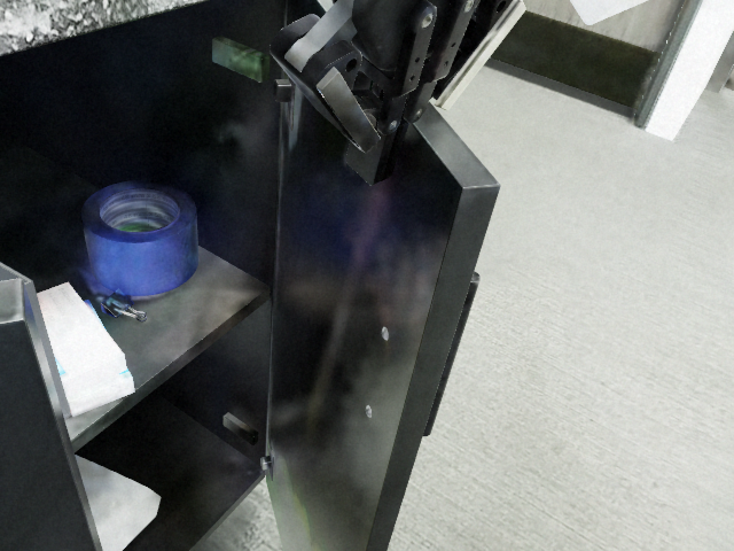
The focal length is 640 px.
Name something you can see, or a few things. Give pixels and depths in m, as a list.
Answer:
- blue hollow cylinder (127,257): 0.636 m

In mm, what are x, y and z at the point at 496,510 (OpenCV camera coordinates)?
(219, 397, 1078)

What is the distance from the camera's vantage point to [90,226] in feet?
2.08

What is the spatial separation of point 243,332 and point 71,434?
0.902 feet

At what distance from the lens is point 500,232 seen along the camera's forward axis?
5.588 ft

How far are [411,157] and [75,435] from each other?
1.308 ft

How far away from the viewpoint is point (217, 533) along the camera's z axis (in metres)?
0.99

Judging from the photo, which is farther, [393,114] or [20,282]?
[393,114]

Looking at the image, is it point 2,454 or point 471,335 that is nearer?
point 2,454

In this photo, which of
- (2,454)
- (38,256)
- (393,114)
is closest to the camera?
(2,454)

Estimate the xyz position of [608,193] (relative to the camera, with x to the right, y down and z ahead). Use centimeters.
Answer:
(73.5, -25.0, 193.5)

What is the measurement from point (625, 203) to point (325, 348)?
1621 millimetres

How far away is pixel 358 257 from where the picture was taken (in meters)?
0.41

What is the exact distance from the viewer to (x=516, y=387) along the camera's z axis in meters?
1.29

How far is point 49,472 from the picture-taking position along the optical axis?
0.23m

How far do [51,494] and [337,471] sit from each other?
12.66 inches

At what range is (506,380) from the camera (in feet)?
4.28

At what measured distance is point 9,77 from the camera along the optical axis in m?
0.80
